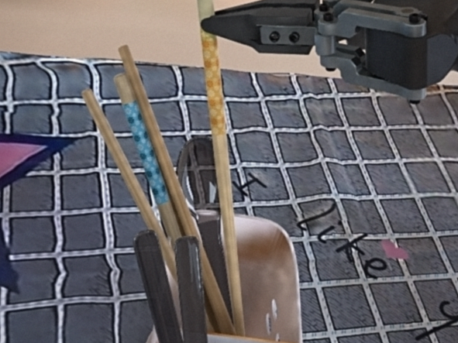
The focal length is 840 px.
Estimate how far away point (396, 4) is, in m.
0.407
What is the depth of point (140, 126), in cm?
49.1
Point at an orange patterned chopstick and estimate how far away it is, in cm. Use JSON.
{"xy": [208, 1], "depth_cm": 43.2}
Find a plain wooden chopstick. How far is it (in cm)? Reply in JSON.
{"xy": [152, 220], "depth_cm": 48.5}
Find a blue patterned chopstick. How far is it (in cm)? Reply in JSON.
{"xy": [121, 79], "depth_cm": 48.4}
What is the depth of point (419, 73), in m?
0.369
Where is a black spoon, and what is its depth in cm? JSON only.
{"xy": [191, 336], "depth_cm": 46.3}
